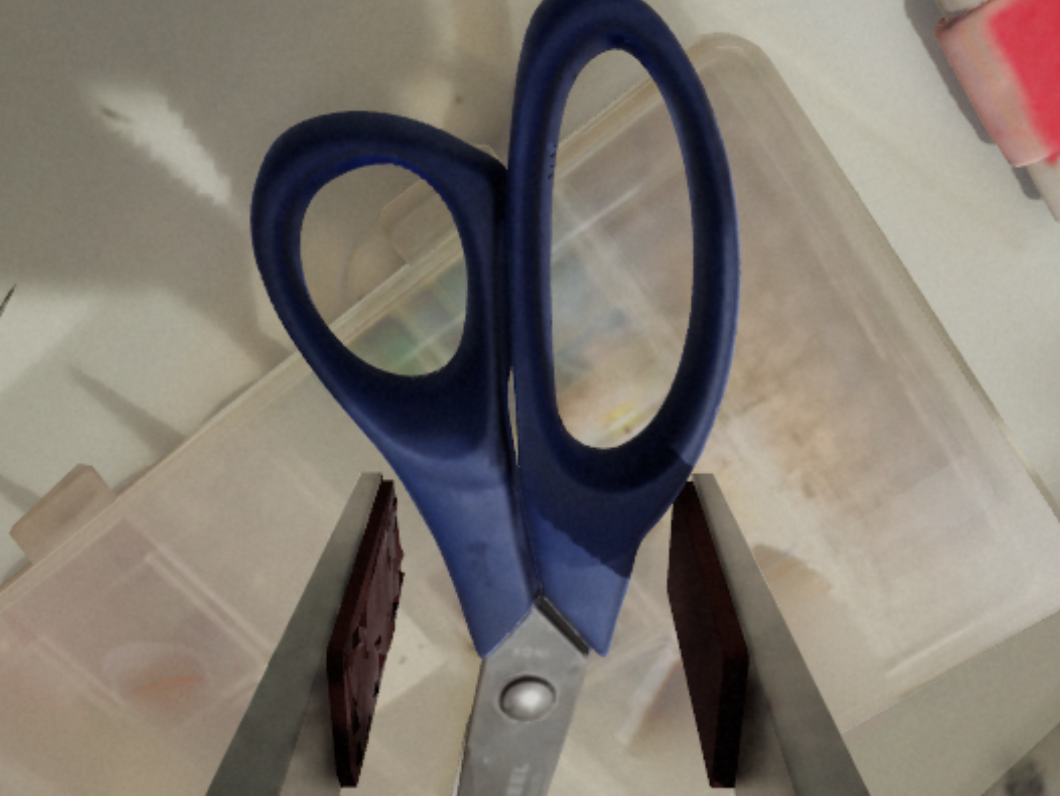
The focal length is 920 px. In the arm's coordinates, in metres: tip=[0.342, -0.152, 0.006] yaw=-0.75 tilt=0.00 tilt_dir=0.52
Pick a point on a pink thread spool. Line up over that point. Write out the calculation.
Pink thread spool: at (1034, 53)
Where the gripper would land: (536, 494)
Error right in the picture: about 0.083 m
Error up in the picture: about 0.072 m
Picture right, in the arm's axes = (cos(yaw), sin(yaw)) = (cos(-0.75), sin(-0.75)) = (0.732, -0.682)
Picture up, in the arm's axes = (-sin(yaw), cos(yaw)) = (0.682, 0.732)
Move = error right * picture right + error up * picture up = 0.083 * (0.732, -0.682) + 0.072 * (0.682, 0.732) = (0.110, -0.004) m
Target = tip + move = (0.342, -0.152) + (0.110, -0.004) = (0.452, -0.156) m
Length of the move = sqrt(0.110^2 + (-0.004)^2) = 0.110 m
Already lined up (within 0.02 m)? 0.110 >= 0.02, so no
